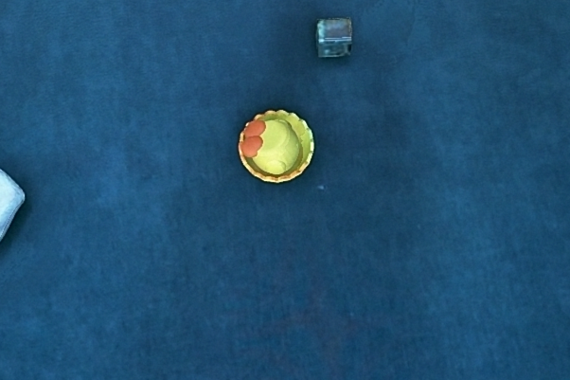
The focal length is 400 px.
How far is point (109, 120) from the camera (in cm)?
26.6
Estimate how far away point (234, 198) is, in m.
0.25
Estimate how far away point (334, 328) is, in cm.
23.2
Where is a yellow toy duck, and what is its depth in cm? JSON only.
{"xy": [263, 148], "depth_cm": 22.9}
